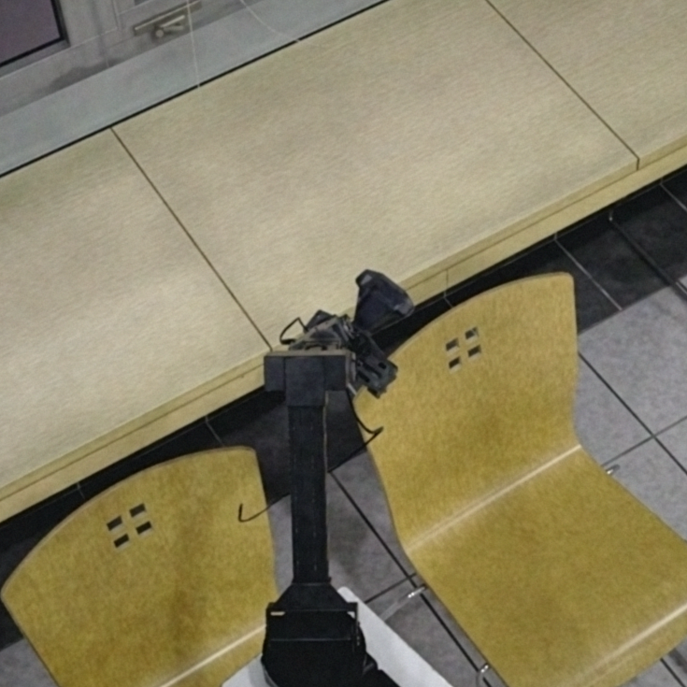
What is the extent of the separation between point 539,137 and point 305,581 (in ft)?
4.199

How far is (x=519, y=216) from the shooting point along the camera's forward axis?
281.6 cm

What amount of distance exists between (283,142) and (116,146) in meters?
0.300

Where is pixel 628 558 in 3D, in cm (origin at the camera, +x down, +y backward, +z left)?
(35.2, -272.2, -46.7)

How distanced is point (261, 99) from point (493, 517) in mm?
866

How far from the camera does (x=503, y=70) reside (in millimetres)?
3033

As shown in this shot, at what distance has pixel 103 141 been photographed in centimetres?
297.7

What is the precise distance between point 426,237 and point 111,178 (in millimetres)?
573

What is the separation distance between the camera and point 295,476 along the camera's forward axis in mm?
1871

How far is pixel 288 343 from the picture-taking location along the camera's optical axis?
2.222m

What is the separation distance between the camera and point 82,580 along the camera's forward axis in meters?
2.445

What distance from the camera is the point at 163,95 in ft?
9.969

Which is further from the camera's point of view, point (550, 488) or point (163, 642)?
point (550, 488)

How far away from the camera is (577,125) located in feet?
9.639

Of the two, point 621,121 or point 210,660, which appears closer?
point 210,660

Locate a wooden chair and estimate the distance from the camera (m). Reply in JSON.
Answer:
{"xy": [544, 559], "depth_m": 2.742}

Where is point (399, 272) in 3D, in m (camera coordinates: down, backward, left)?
(-0.118, -2.754, -0.093)
